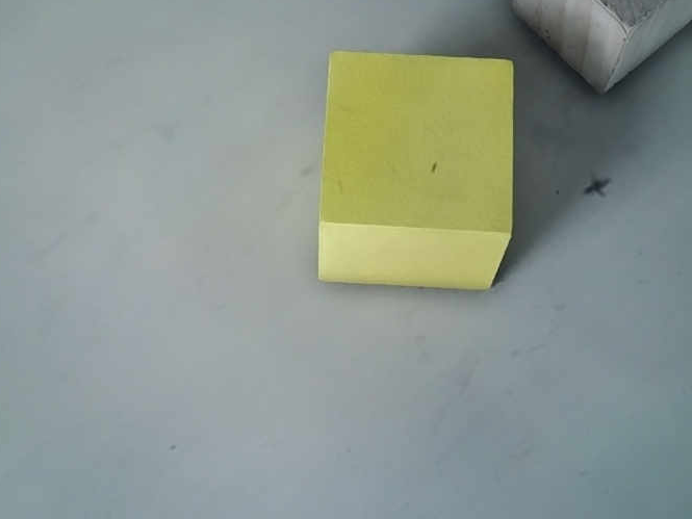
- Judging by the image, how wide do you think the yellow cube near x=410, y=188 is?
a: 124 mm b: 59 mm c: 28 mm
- b: 59 mm
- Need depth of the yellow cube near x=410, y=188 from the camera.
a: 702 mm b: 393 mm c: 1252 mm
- b: 393 mm
